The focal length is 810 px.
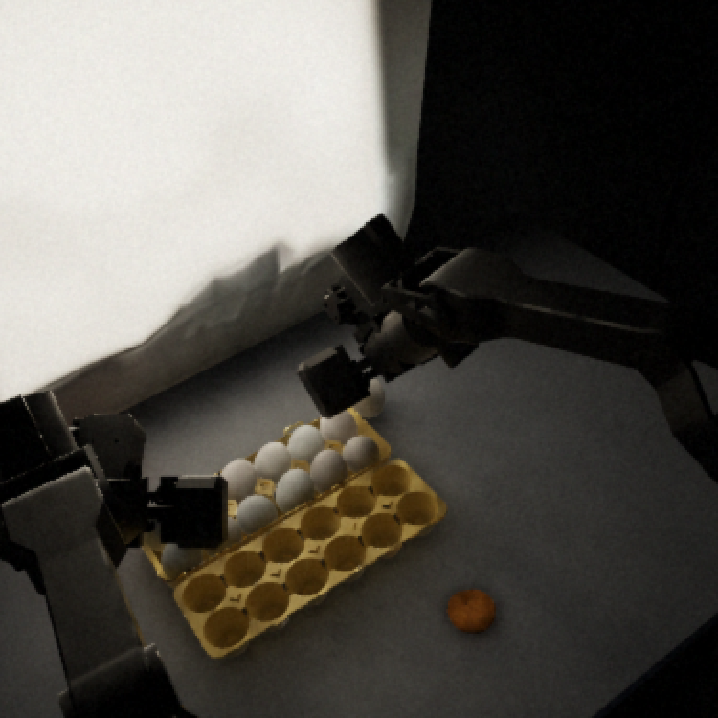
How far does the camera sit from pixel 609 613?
740mm

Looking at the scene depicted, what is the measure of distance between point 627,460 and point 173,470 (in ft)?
1.64

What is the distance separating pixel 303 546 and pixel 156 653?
1.341ft

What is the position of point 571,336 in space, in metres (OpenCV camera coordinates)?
(0.154, -0.016, 0.592)

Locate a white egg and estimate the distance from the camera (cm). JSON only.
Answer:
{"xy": [359, 452], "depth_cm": 83.7}

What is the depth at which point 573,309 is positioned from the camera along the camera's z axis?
23.13 inches

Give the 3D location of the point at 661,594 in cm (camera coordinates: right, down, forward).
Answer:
(28.4, 22.1, 75.0)

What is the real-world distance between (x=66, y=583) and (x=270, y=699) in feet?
1.04

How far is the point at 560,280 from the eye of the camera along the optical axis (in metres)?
1.10

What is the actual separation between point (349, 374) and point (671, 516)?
1.167 ft

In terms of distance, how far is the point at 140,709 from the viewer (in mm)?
373

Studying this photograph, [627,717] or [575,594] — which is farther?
[627,717]

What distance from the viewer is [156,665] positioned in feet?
1.26

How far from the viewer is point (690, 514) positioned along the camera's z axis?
2.669 feet

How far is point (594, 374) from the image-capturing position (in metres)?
0.97

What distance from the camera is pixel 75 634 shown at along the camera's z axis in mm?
413

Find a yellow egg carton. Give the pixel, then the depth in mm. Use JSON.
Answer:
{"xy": [404, 494], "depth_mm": 814}

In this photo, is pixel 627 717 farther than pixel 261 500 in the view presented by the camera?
Yes

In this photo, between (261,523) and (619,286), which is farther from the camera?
(619,286)
